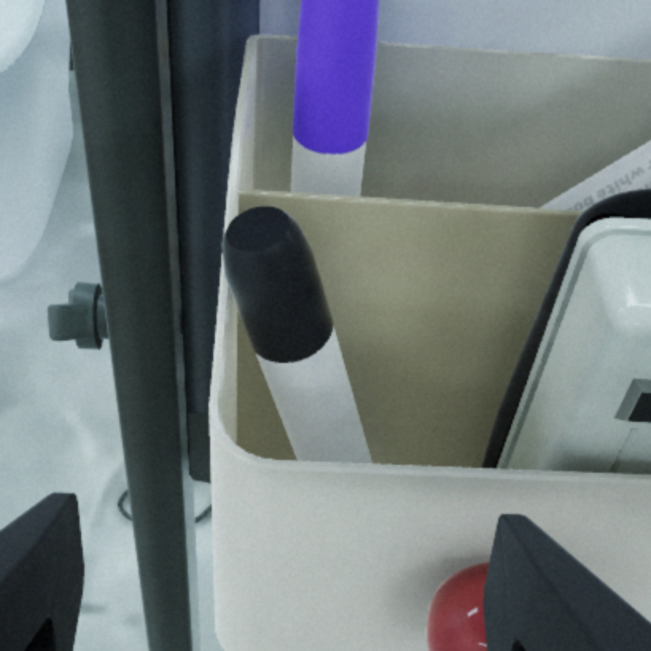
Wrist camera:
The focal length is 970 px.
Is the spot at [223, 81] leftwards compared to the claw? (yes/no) Yes
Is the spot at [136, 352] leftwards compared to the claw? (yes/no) Yes
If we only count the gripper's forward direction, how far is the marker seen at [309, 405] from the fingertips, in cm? Approximately 7.7cm
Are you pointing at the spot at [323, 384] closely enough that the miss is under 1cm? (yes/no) No
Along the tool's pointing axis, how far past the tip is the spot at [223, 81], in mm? Approximately 140mm
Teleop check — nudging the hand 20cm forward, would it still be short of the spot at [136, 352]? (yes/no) No
